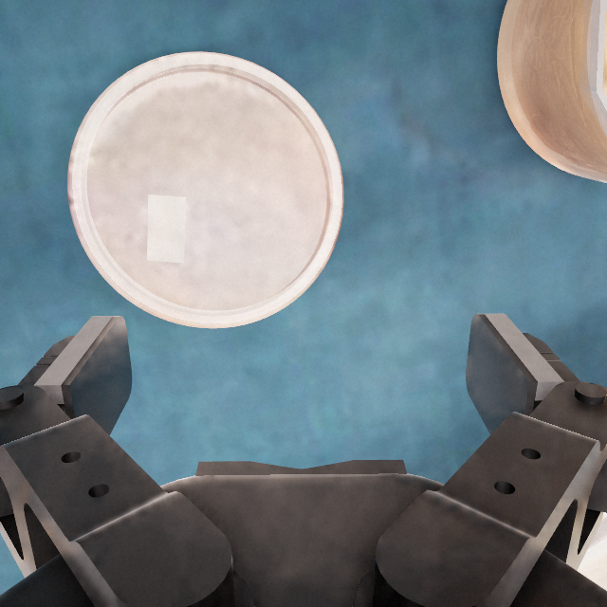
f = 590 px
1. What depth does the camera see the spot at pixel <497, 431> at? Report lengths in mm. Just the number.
84
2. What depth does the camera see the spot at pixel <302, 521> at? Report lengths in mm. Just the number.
76
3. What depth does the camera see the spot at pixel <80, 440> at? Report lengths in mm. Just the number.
82
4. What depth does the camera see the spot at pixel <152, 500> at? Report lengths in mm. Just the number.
70
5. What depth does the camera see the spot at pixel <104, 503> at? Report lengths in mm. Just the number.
70
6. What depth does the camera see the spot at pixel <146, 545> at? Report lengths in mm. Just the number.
60
